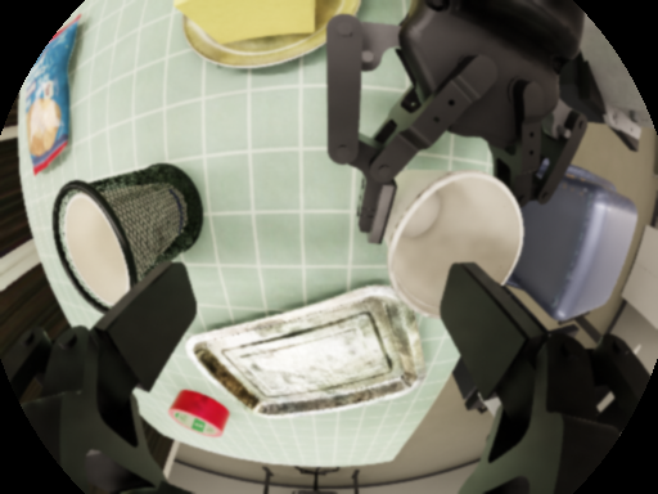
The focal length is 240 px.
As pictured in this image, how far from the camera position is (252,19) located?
95 mm

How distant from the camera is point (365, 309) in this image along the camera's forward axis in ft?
0.712

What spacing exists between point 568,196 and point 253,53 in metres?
0.388

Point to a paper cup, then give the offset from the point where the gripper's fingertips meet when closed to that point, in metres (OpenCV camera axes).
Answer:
[482,228], offset (0.096, -0.022, 0.045)

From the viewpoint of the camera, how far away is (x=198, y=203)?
0.171 m

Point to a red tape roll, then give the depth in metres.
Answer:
(212,421), 0.270 metres

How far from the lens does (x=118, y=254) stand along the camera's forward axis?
136 mm

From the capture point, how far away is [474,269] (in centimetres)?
6.0

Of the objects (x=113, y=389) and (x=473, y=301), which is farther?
(x=473, y=301)

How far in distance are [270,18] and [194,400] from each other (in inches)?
17.97

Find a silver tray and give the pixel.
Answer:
[347, 372]

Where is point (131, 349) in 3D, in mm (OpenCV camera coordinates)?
(-47, 24, 40)

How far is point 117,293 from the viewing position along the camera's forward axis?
0.116m

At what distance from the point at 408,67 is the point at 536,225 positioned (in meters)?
0.349

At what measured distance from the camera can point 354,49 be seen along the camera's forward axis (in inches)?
2.40

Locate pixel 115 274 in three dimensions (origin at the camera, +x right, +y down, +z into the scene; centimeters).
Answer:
(-15.6, 2.0, 12.5)

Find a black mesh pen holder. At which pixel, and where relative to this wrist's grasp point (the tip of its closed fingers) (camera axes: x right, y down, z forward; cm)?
[183,179], offset (-11.1, -6.5, 8.3)

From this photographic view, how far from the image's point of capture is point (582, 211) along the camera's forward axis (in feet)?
0.579

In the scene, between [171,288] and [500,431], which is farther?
[171,288]

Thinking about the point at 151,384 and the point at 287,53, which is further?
the point at 287,53
